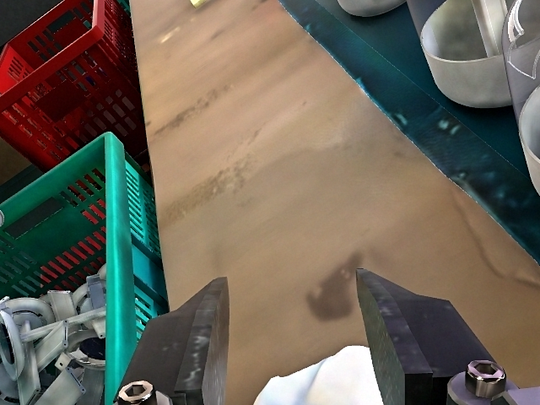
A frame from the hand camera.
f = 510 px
Input: Distance, the white plastic fitting located at column 63, row 388 to the green crate located at column 127, row 247?
A: 316 mm
B: 460 mm
Output: A
Input: Is the gap between the camera and the white plastic fitting located at column 63, row 388 smaller than 1000 mm?
A: No
B: Yes
Output: B
Input: Is it the green crate located at column 127, row 247 or the point at column 508, row 178 that's closer to the camera?
A: the point at column 508, row 178
B: the green crate located at column 127, row 247
Output: A
Input: Give the depth of the point at column 503, row 372 relative to the camera.
A: 151 mm
B: 223 mm
C: 69 mm
D: 102 mm
Output: C
Input: Is the point at column 241, row 31 further back in the scene than the point at column 529, row 252?
A: No
B: Yes
Output: B
